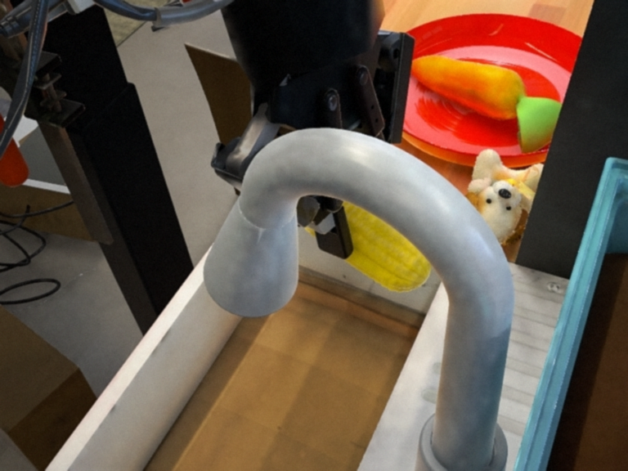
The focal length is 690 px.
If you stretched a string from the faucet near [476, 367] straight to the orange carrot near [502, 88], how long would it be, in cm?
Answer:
My estimate is 31.9 cm.
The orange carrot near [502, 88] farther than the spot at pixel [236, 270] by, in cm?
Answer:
Looks like 23.7 cm.
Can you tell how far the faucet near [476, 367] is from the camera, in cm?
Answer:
The depth is 21.8 cm.
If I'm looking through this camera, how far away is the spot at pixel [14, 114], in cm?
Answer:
Looks like 21.4 cm.
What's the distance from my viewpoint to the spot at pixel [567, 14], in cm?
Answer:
It's 61.6 cm away.
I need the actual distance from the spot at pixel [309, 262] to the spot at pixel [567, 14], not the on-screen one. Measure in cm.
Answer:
Roughly 32.7 cm.
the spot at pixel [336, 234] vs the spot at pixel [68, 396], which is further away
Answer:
That would be the spot at pixel [68, 396].
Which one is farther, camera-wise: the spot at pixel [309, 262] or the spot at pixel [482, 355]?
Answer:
It would be the spot at pixel [309, 262].
